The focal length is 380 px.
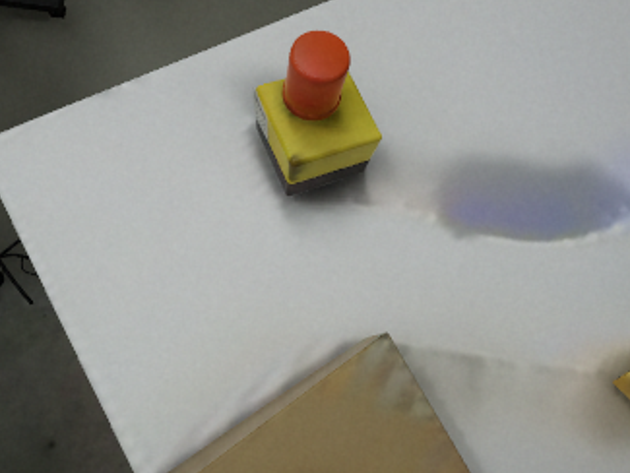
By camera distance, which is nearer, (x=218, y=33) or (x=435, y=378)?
(x=435, y=378)

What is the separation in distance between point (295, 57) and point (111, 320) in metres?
0.226

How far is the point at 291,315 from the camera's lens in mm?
294

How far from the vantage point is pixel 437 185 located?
1.107 ft

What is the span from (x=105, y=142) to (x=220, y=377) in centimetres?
21.3

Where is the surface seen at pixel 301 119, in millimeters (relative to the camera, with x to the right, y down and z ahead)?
(-9, -84, 275)

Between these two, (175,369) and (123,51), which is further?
(123,51)

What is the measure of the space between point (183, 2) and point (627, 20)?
4.181 feet

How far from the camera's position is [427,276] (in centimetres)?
31.2

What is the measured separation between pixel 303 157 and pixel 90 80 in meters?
1.189

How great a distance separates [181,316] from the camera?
286 mm

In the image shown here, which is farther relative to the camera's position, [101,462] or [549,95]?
[101,462]

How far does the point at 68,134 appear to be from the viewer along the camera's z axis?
0.320 m

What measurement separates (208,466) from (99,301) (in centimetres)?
15.9

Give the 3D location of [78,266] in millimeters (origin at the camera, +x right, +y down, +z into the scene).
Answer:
(-179, 24, 290)

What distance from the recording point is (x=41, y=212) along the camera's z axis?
0.300 m

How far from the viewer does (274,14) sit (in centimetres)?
131.1

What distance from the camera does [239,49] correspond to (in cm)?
35.8

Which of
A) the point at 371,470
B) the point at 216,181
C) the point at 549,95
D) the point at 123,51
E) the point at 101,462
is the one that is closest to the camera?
the point at 371,470

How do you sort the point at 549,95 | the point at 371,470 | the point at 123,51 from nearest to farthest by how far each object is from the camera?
the point at 371,470, the point at 549,95, the point at 123,51

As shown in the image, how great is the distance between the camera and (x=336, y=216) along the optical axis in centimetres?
32.0

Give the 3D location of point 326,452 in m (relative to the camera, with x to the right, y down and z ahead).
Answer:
(0.006, 0.114, 0.193)

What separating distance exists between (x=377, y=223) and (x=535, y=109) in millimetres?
206
